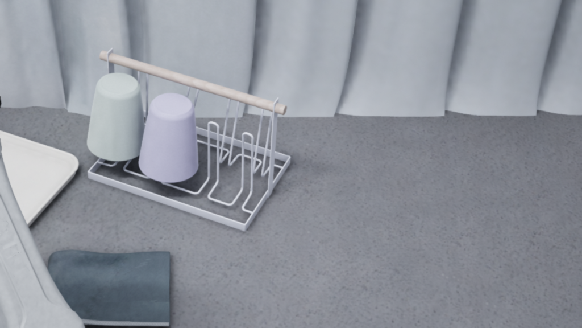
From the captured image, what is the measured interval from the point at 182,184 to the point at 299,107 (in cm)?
24.7

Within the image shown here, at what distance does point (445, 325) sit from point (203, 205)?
0.381 meters

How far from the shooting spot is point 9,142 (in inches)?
58.19

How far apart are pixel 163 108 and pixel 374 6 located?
0.381 meters

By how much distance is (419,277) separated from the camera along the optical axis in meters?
1.334

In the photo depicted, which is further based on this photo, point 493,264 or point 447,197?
point 447,197

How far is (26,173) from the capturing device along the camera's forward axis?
56.40 inches

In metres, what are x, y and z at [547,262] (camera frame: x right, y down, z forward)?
(0.352, 0.135, 1.372)

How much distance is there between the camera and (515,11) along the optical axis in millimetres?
1520

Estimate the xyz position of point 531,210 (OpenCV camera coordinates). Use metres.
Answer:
(0.349, 0.068, 1.450)

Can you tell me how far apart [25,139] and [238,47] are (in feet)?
1.127

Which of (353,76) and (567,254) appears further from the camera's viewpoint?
(353,76)

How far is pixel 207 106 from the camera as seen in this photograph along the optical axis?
5.121 feet

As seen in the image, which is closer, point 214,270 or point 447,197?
point 214,270

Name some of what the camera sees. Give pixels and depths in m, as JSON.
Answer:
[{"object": "purple cup", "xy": [175, 151], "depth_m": 1.359}, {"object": "white cup rack", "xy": [108, 55], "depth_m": 1.389}, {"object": "light green cup", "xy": [114, 117], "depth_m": 1.368}]

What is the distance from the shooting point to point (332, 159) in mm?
1510

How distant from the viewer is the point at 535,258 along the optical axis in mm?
1376

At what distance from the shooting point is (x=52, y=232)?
4.443 feet
